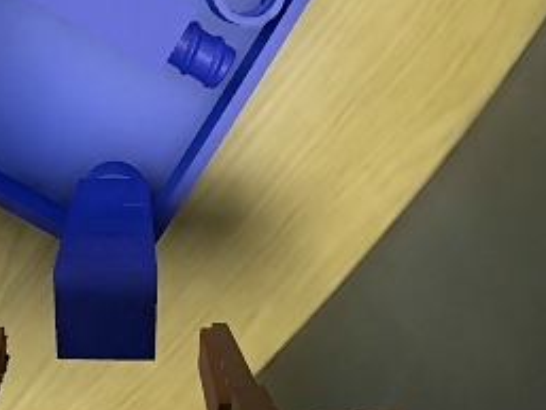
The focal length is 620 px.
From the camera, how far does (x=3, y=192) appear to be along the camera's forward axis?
25.0 centimetres

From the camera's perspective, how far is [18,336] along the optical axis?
303mm

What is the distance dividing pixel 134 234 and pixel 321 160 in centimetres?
13.6

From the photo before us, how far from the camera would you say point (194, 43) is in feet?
0.811

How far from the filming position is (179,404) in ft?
1.103

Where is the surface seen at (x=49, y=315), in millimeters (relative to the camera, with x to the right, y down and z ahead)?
(-113, 58, 303)

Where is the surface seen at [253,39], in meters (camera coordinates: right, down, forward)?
(-0.007, -0.075, 0.279)

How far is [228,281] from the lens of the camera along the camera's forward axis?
0.318m

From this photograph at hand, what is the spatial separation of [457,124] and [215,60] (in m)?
0.141

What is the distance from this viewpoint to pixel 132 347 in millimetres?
176

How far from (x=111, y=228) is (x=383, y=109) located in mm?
164

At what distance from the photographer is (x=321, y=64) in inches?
11.60

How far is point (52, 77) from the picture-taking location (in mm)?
263
